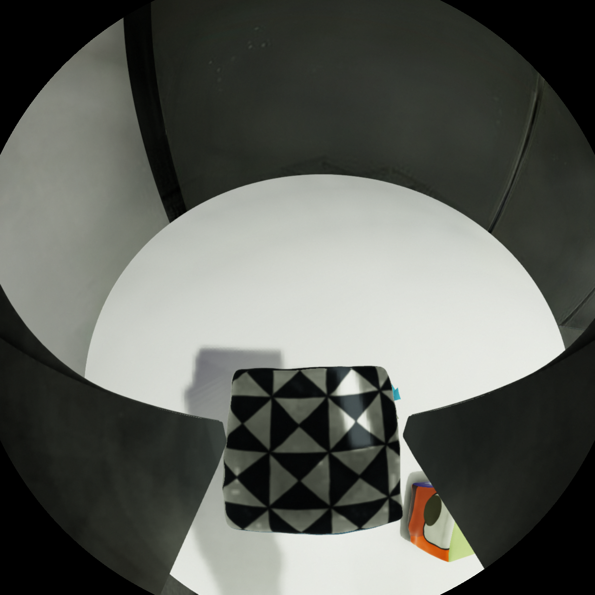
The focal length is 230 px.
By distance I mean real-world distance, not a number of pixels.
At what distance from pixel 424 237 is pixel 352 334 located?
1.034 feet

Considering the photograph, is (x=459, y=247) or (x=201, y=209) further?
(x=201, y=209)

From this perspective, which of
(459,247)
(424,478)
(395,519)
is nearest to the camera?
(395,519)

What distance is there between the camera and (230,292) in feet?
1.117

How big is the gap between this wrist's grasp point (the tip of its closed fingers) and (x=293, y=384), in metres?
0.026

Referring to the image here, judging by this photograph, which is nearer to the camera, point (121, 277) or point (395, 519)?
point (395, 519)

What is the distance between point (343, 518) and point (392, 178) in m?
0.900

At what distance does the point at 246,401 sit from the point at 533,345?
1.643 ft

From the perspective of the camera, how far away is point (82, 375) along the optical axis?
1.595ft

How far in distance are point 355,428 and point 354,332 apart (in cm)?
21.7

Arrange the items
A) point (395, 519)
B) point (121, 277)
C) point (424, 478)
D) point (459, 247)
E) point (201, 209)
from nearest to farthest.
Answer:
1. point (395, 519)
2. point (424, 478)
3. point (121, 277)
4. point (459, 247)
5. point (201, 209)

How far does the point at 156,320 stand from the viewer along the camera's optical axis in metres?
0.306

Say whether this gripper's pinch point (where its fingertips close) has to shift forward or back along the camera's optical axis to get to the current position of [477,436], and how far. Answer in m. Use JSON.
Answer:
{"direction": "back", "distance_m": 0.039}

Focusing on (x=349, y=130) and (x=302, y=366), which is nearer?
(x=302, y=366)

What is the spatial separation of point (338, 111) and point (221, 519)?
964mm

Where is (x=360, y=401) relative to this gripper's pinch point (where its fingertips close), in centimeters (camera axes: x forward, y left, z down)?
(1.5, -2.0, -0.7)

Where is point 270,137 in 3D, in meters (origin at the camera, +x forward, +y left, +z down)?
(0.678, 0.097, -0.577)

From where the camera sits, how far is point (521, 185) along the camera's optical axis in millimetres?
521

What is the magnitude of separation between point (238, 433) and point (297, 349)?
0.199 meters

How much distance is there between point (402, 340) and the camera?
285 millimetres

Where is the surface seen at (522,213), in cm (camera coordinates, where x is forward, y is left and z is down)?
(60.3, -100.2, -37.5)

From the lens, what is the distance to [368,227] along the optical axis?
0.455 meters

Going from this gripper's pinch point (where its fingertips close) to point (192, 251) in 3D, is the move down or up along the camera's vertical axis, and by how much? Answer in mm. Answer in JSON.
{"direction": "up", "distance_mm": 143}

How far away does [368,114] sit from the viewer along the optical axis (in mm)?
549

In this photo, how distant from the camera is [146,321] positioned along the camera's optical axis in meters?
0.304

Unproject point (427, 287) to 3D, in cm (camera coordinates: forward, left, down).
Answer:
(34.5, -22.2, -1.6)

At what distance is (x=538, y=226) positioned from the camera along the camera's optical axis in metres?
0.608
